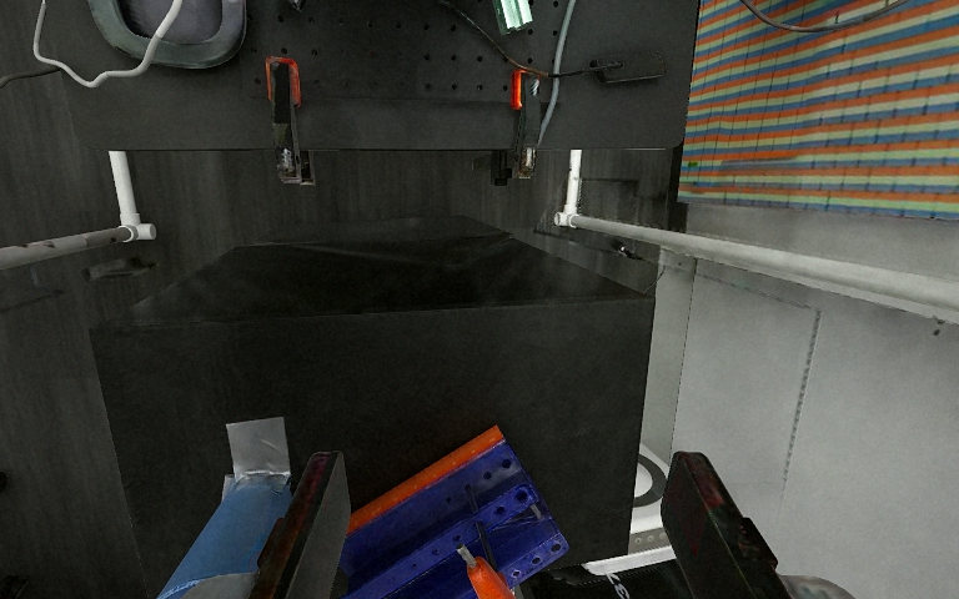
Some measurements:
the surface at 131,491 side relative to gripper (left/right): Left
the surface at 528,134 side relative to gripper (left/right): Right
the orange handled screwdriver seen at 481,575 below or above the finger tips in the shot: Below
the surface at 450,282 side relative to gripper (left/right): Left
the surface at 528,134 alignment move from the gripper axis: Right by 0.04 m; up by 0.03 m
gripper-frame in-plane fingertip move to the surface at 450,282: Left by 0.04 m; down by 0.14 m
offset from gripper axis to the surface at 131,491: Left by 0.31 m; down by 0.24 m
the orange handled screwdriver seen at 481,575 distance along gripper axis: 0.10 m
